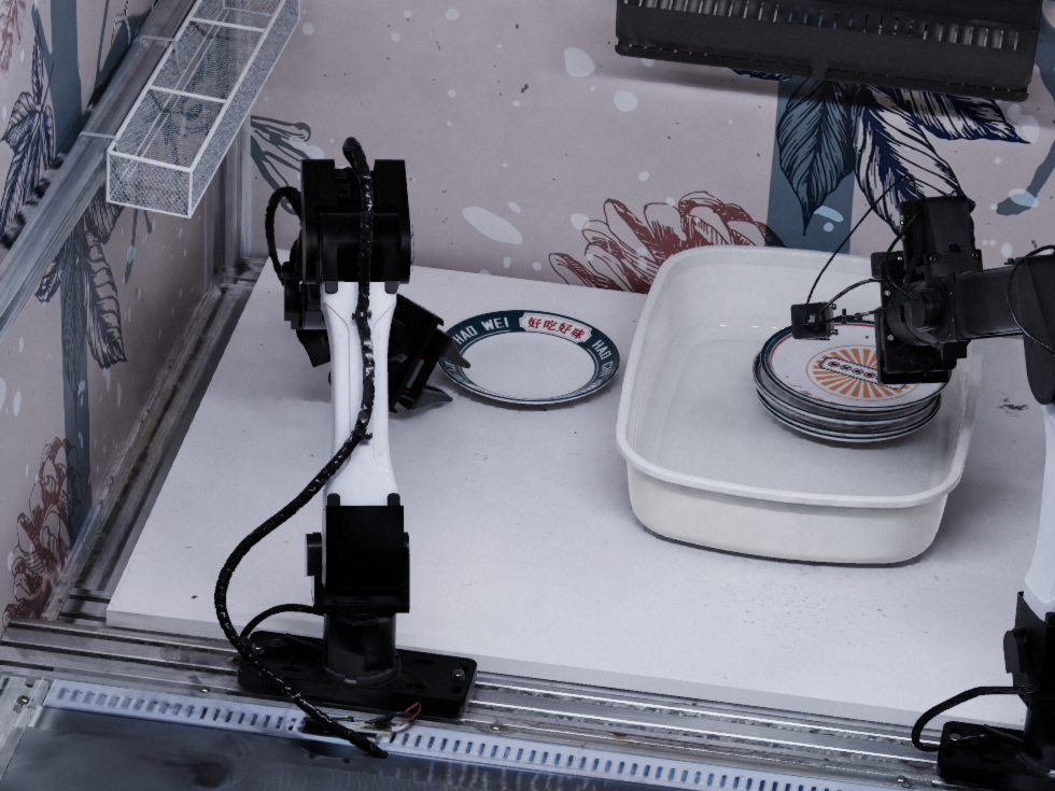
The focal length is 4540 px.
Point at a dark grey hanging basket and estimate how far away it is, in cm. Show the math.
Position in the image: (955, 61)
Edge pixels: (615, 51), (1035, 51)
Apparent size = 1035 - 615 = 420 px
Real size ≈ 39.7 cm
Depth = focal length * real size / apparent size = 4540 * 39.7 / 420 = 429.1 cm
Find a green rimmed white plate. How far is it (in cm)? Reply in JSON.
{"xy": [559, 365], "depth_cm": 442.0}
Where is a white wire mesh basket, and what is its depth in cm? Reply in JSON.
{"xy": [114, 187], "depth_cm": 401.0}
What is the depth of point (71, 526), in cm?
416.6
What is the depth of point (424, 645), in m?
3.990
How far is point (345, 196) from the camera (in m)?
3.942
